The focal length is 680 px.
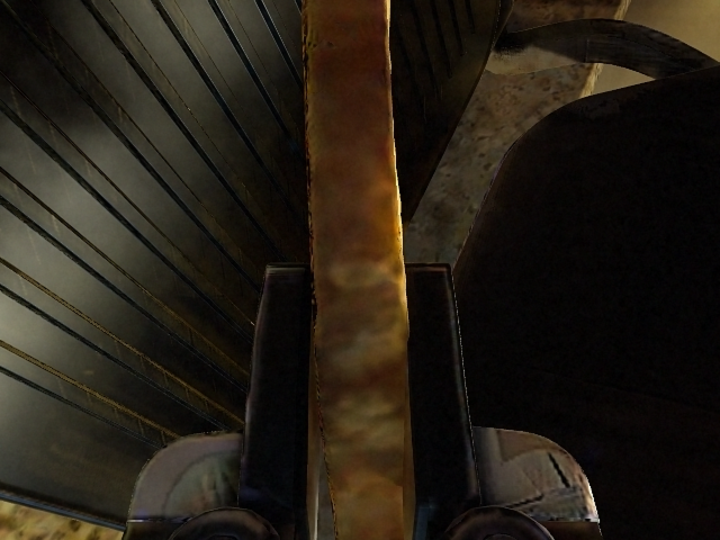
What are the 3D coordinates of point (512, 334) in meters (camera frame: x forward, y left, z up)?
(0.308, -0.069, -0.029)

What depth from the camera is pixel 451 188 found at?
471 mm

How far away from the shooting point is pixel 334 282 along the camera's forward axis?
0.080m

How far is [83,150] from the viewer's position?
148mm

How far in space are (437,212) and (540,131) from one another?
0.342 ft

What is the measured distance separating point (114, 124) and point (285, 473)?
10.8 cm

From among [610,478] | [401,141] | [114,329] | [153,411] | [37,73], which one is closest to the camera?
[37,73]

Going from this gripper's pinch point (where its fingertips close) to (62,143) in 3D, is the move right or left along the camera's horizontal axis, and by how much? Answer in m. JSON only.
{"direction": "left", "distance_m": 0.062}

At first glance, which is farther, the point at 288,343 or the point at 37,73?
the point at 37,73

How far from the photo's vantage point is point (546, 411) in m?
0.272

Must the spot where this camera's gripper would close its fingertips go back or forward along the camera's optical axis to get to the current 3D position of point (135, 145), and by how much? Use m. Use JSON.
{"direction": "forward", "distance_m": 0.055}

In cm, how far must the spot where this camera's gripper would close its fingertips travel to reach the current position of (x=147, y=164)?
8.6

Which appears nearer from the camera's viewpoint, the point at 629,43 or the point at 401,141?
the point at 401,141

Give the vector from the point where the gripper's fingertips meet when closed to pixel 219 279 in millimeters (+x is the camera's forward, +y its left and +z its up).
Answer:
(99, 42, 3)

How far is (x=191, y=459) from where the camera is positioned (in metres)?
0.075

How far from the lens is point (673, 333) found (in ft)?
0.829

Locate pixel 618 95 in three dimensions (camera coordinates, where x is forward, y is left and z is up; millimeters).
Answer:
(352, -135, 91)

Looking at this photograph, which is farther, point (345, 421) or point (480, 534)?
point (345, 421)

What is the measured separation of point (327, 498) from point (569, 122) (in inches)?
9.86

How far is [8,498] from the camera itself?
15.4 centimetres

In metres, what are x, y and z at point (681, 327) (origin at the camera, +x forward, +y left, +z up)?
(0.252, -0.120, -0.022)

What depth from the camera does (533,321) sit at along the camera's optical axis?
0.304 m

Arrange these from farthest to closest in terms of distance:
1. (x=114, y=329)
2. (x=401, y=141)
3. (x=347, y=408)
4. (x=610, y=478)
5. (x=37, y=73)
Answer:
1. (x=401, y=141)
2. (x=610, y=478)
3. (x=114, y=329)
4. (x=37, y=73)
5. (x=347, y=408)

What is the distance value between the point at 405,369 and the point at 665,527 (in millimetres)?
174

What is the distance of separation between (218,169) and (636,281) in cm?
18.1

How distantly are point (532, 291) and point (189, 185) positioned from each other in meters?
0.187

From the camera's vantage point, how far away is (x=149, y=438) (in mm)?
189
